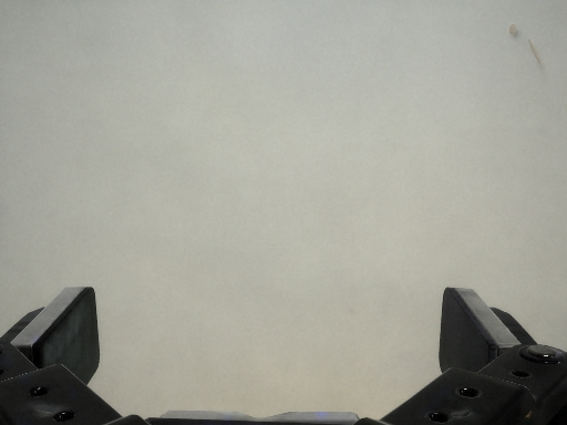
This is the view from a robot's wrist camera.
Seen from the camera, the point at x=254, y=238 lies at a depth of 27.0cm.
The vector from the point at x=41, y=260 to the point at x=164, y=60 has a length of 9.6cm.
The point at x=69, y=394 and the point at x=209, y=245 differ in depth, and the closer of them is the point at x=69, y=394.
